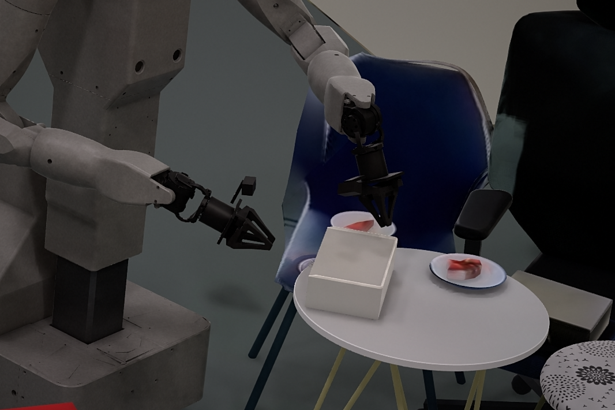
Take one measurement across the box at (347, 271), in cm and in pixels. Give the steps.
Actual span ≈ 16.8 cm
Endpoints: (308, 264), (389, 279)
Span in the image = √((389 - 308)² + (279 - 264)²) = 82 px
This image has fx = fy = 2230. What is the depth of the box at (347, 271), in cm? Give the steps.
Distance = focal length · actual span / span in the image = 2230 · 16.8 / 82 = 456.9 cm
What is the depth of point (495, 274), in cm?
459.9
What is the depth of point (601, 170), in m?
5.10
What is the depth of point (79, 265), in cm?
492.4
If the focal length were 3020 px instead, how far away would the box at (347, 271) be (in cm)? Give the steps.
Distance = focal length · actual span / span in the image = 3020 · 16.8 / 82 = 618.7 cm
